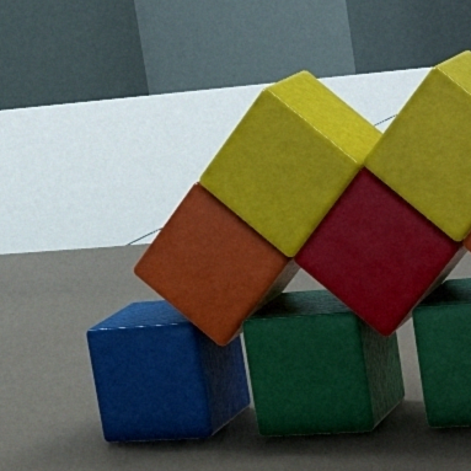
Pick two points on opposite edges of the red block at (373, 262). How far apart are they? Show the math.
True size ~ 4.9 cm
Endpoints: (343, 303), (415, 207)
Size in the image = sqrt((415 - 343)**2 + (303 - 207)**2) = 120 px
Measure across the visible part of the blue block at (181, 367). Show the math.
True size ~ 6.5 cm
Endpoints: (94, 381), (243, 358)
Size in the image = sqrt((243 - 94)**2 + (381 - 358)**2) = 151 px
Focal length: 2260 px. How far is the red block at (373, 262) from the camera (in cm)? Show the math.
Distance = focal length * true size / size in the image = 2260 * 4.9 / 120 = 92.3 cm
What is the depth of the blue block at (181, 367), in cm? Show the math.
Distance = focal length * true size / size in the image = 2260 * 6.5 / 151 = 97.3 cm
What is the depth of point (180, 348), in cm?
91.3
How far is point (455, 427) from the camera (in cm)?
88.0
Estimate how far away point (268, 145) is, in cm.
87.4
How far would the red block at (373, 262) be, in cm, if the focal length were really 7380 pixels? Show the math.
Distance = focal length * true size / size in the image = 7380 * 4.9 / 120 = 301.4 cm
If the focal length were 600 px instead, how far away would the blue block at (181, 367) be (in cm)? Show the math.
Distance = focal length * true size / size in the image = 600 * 6.5 / 151 = 25.8 cm
